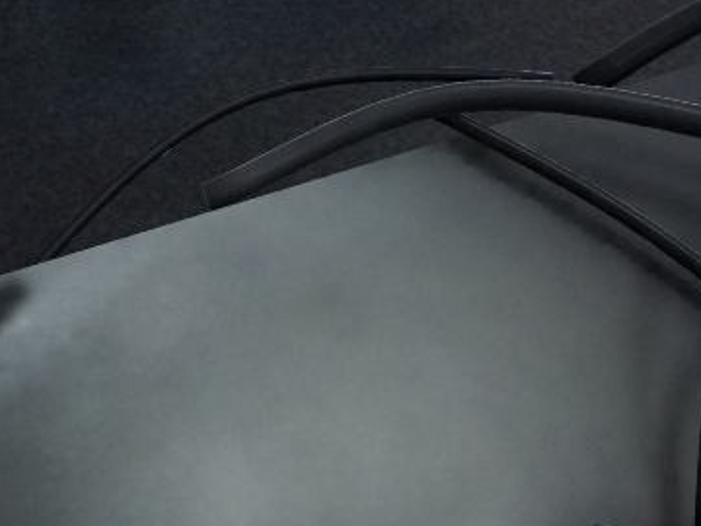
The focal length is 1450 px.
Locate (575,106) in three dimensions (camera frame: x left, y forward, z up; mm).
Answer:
(-36, 239, 25)

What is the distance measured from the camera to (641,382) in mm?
227

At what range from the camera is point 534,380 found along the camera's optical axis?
225mm

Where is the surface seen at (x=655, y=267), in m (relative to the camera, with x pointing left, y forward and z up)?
(-0.048, 0.239, -0.001)

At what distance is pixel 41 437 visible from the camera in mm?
209

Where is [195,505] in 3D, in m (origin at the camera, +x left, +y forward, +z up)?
(0.022, 0.206, -0.035)

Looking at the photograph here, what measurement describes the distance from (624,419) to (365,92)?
993 millimetres

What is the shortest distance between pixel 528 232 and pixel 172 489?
0.07 metres

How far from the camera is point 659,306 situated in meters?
0.23

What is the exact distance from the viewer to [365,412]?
0.716 feet

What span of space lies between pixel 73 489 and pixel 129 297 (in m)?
0.03

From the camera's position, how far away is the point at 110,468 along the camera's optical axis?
8.17 inches

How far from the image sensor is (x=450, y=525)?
21.0cm

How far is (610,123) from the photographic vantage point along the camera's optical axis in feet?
0.83

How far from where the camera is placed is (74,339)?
0.22 metres

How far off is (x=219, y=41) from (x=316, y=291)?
100.7 cm
